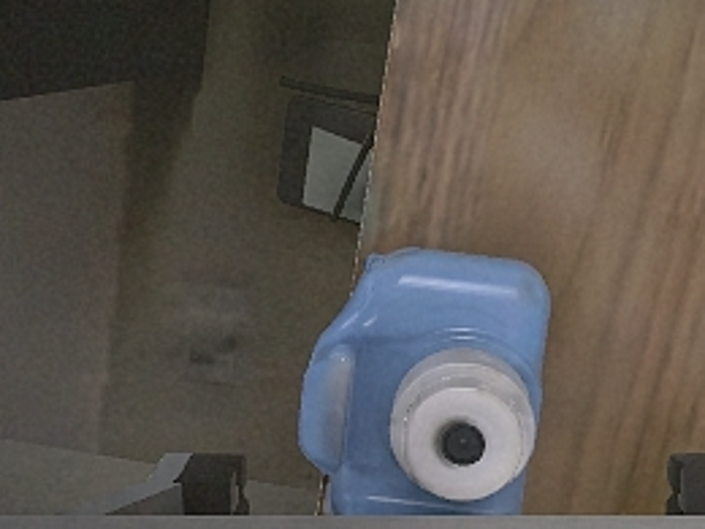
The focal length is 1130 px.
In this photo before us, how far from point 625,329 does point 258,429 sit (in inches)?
38.08

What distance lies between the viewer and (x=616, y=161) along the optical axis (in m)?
0.292

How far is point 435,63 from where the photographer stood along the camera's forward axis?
0.954 feet

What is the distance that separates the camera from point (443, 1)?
0.943 ft

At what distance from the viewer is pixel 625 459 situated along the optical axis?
308 millimetres

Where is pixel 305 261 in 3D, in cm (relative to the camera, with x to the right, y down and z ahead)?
(-4.9, -0.3, 119.6)

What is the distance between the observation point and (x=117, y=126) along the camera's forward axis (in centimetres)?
118.3

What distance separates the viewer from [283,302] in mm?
1206

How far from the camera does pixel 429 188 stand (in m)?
0.297

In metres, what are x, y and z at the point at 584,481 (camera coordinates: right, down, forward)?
(0.065, 0.061, 0.310)

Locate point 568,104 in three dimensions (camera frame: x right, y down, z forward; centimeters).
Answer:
(5.6, -4.2, 29.0)

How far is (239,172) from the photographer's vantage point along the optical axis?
1.182 m

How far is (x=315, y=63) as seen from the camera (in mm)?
1153

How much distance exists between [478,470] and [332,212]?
88.6cm
